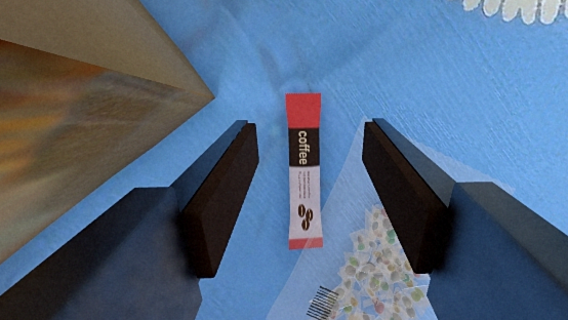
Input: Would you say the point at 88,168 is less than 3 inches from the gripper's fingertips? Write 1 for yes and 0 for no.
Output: 0
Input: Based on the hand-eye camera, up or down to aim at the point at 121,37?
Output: Looks like up.
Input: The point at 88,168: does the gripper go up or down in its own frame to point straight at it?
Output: Go down.
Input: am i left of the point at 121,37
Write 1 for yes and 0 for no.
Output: 0
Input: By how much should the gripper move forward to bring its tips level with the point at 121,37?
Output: Still 0.6 inches.
